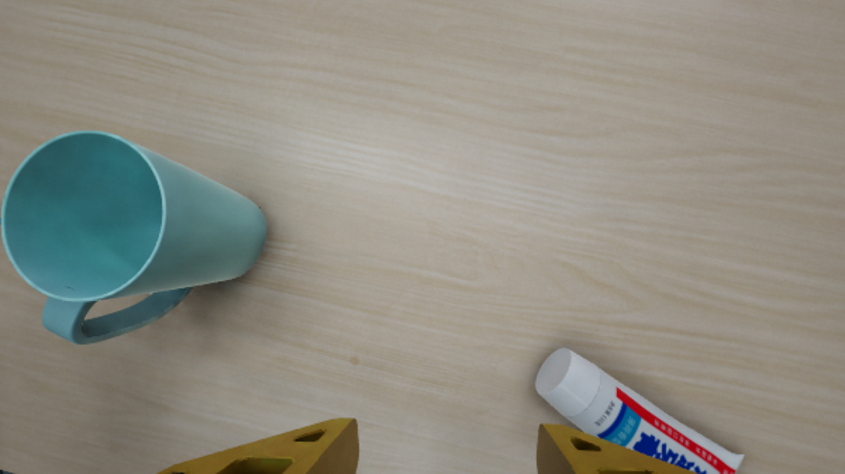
Q: Is the teal mug located at <75, 224> higher or lower than the gripper's aim point in the wrist camera, and by what distance (inches)? Roughly is fine.
A: up 1
Q: Along the approach direction, how far is the teal mug located at <75, 224> past the fingertips (inches)? Roughly is fine. Just the number.
A: 5
Q: Quick one: in the hand's frame, is point <672, 210> up or down from the tool line, and how far (inches)? Roughly is fine.
A: up 1
